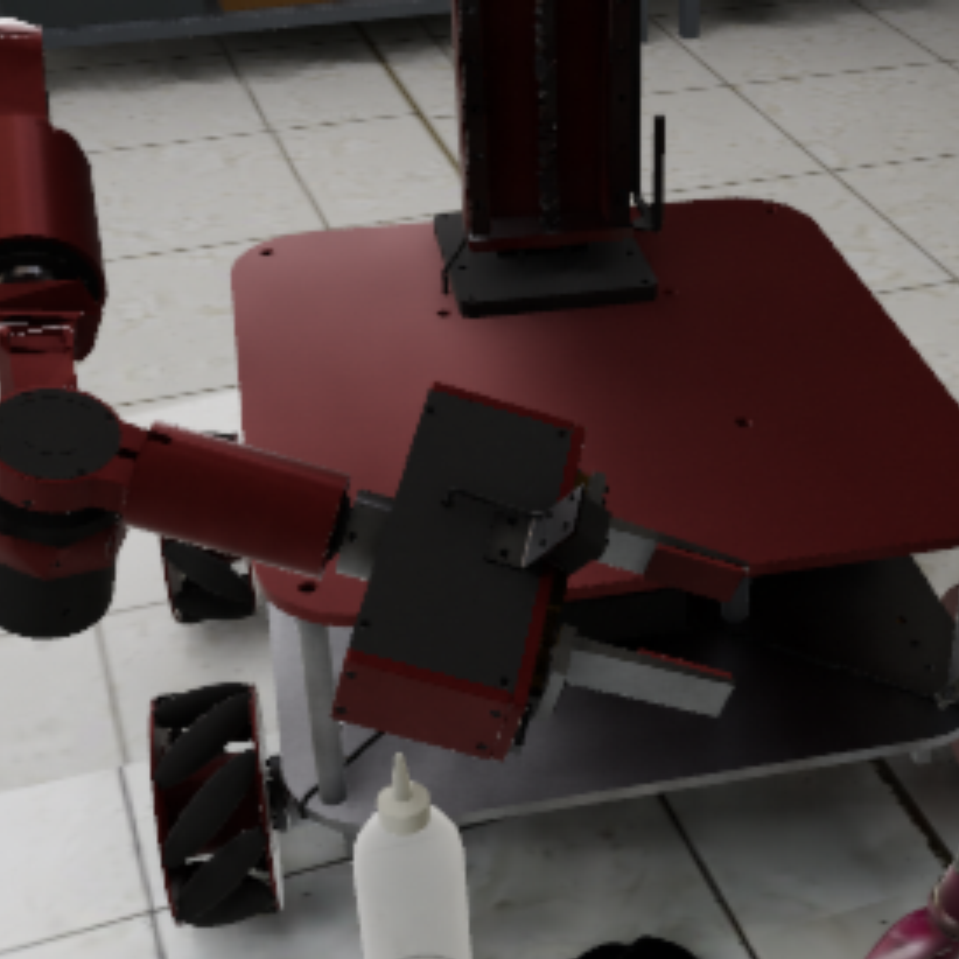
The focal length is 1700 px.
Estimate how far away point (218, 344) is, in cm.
208.3
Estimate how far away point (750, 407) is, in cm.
130.2
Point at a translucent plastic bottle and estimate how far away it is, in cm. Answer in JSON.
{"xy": [432, 929], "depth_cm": 112.1}
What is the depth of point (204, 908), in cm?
120.0
